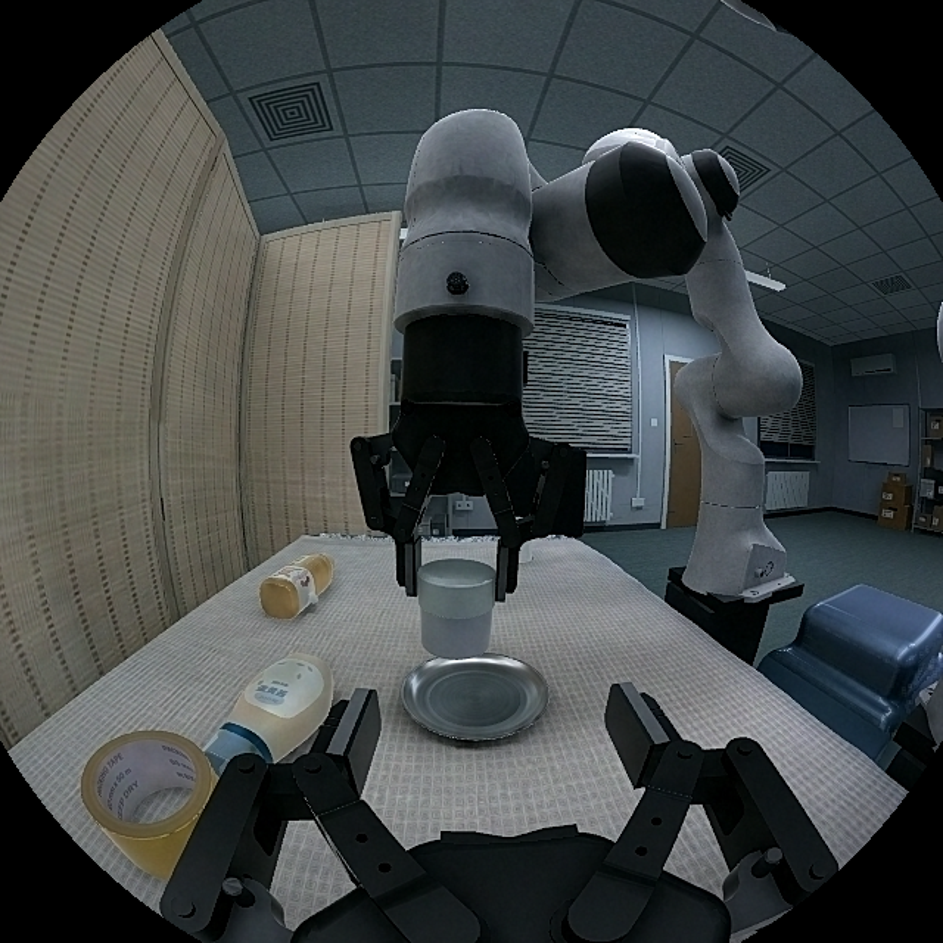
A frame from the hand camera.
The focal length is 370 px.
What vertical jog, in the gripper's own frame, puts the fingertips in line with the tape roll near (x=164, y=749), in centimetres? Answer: 9.8 cm down.
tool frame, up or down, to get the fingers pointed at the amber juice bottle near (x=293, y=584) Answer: Down.
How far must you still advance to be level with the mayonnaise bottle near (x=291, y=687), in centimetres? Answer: 11.4 cm.
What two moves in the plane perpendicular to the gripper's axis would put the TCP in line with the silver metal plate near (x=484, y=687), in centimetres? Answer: 0.4 cm right, 14.0 cm down.
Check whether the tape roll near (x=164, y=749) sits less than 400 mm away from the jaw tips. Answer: Yes.
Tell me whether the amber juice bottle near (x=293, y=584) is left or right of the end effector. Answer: Left.
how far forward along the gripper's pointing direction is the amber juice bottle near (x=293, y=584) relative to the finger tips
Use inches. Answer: 12.5 in.
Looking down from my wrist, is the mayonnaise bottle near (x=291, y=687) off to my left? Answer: Yes.
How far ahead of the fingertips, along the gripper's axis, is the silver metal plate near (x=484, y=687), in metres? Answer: 0.195 m.
